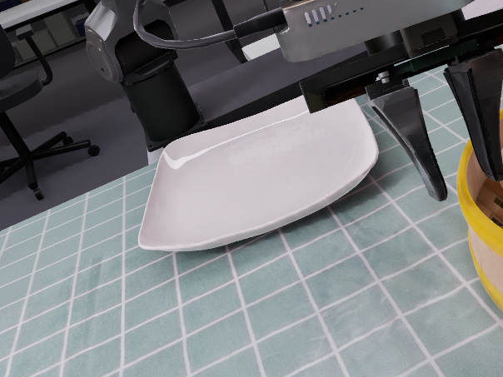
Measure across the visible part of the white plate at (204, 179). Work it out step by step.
True size ≈ 24.0 cm
Edges: (144, 213), (373, 132)
Apparent size = √((373 - 144)² + (213 - 132)²) = 243 px
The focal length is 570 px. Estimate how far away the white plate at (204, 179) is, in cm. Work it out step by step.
Depth = focal length × true size / apparent size = 570 × 24.0 / 243 = 56.3 cm
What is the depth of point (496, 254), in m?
0.317
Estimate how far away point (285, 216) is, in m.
0.472
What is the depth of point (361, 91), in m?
0.328
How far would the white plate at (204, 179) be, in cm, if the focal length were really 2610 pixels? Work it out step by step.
Depth = focal length × true size / apparent size = 2610 × 24.0 / 243 = 257.8 cm
